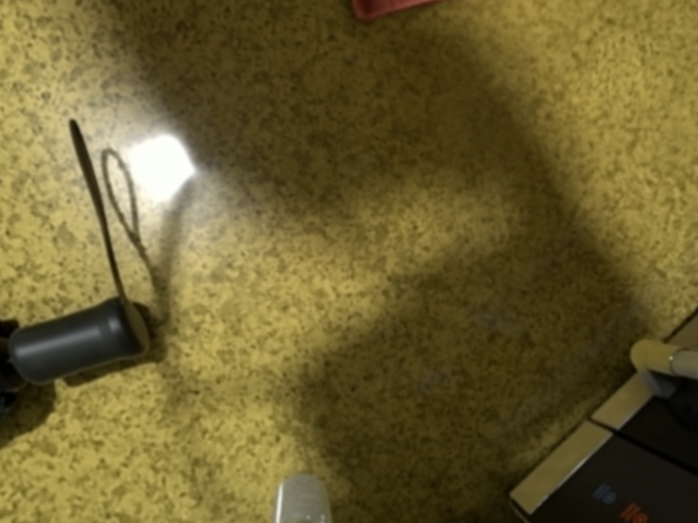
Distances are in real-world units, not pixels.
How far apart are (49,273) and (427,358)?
23.4 cm

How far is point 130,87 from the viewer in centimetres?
30.0

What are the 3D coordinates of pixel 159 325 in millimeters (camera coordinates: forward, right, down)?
(294, -112, 43)

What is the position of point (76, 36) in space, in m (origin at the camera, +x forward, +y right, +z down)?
(0.298, -0.147, -0.118)

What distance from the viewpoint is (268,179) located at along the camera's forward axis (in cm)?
30.5

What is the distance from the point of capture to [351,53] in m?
0.314

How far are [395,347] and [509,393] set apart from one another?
0.089 metres

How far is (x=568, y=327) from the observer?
320 mm

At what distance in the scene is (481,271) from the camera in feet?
1.036

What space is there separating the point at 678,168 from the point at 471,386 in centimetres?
21.3

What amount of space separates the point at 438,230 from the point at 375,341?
8.3 centimetres

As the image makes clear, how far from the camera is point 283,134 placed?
307mm

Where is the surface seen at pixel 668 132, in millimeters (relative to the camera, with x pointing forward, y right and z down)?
(333, 224, -85)

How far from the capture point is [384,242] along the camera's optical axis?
0.310m

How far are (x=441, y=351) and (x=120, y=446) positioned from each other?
8.32 inches

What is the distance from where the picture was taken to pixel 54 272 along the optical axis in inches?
11.42

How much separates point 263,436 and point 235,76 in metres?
0.220

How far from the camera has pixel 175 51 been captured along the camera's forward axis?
11.94 inches
